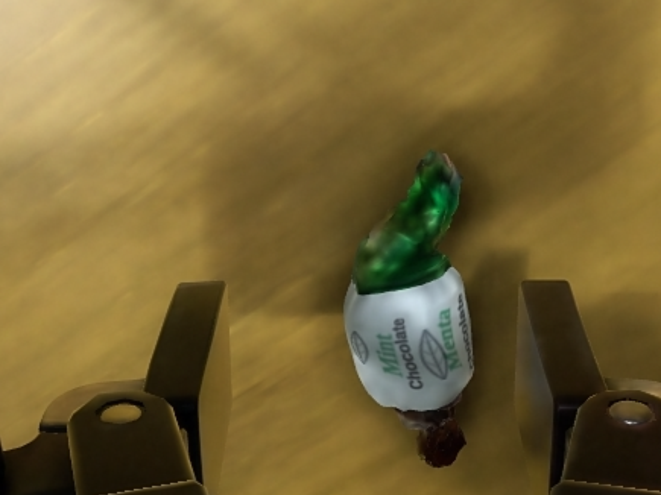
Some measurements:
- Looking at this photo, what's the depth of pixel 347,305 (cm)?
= 20
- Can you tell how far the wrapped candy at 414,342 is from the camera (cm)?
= 20
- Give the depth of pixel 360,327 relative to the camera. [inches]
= 8
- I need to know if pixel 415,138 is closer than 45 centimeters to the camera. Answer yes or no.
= yes
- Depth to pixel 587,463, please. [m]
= 0.13
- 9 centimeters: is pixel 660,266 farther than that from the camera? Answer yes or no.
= yes
